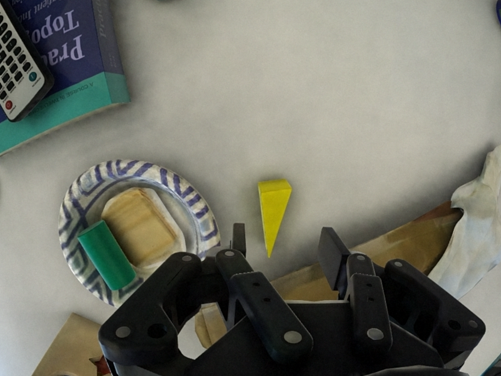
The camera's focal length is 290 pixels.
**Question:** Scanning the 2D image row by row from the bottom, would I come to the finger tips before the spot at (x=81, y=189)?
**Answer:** Yes.

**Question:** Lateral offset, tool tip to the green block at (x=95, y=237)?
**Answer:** Left by 148 millimetres.

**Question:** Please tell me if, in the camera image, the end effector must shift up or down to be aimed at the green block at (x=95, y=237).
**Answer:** Down.

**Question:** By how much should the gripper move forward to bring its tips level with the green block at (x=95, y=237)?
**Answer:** 47 millimetres.

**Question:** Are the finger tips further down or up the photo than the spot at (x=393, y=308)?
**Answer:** Up.

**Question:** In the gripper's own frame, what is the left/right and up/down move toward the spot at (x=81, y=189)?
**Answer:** Left by 154 millimetres, up by 17 millimetres.

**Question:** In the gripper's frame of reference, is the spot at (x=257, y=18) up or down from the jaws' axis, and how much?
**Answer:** Up by 153 millimetres.

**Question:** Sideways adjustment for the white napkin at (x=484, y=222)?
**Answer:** Right by 206 millimetres.

